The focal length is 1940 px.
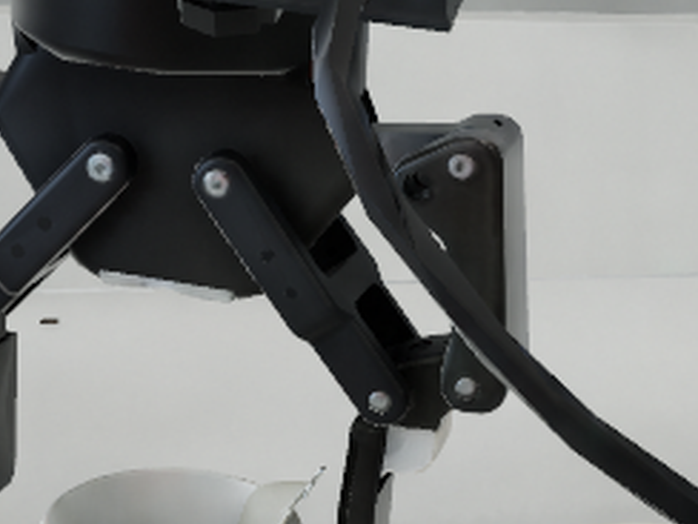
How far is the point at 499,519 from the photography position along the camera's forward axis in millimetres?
583

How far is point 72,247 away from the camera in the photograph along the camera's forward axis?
0.418 meters

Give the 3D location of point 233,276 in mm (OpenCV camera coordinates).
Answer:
(-24, 3, 409)

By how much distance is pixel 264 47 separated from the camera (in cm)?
37.3

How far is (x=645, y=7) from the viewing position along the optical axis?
770 millimetres

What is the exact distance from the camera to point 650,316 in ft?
2.468

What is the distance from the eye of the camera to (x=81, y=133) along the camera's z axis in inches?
16.03

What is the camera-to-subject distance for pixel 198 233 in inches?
16.05

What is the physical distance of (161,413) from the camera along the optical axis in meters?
0.638

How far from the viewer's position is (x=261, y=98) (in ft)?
1.295
